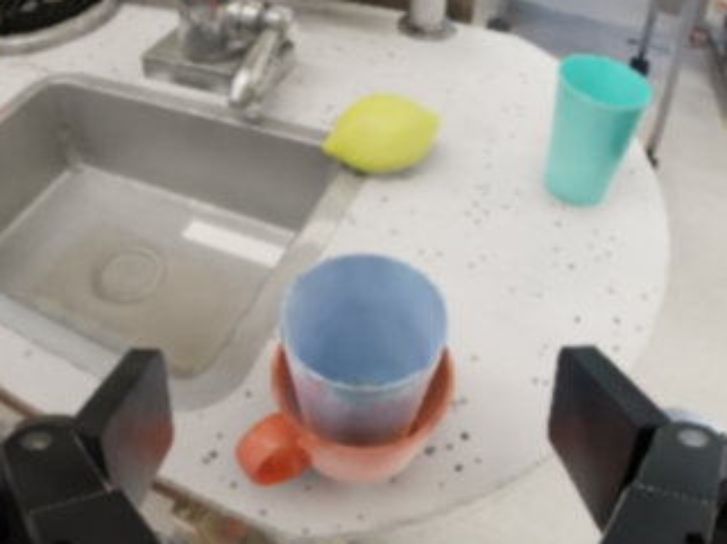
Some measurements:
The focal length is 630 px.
Question: Say whether the blue cup at (370, 354) is located less than 4 inches from the camera that shot this.
Answer: nope

Question: What depth would a depth sensor at the camera report for the teal cup at (580, 146)? Answer in inches. Leave out the unit.
Answer: 11.2

Question: The surface at (592, 46) is how far from the camera? Answer in inches. Leave out the unit.
Answer: 63.6

Question: What's the range from the camera to the surface at (694, 177)? Answer in inches. Leave out the unit.
Answer: 48.8

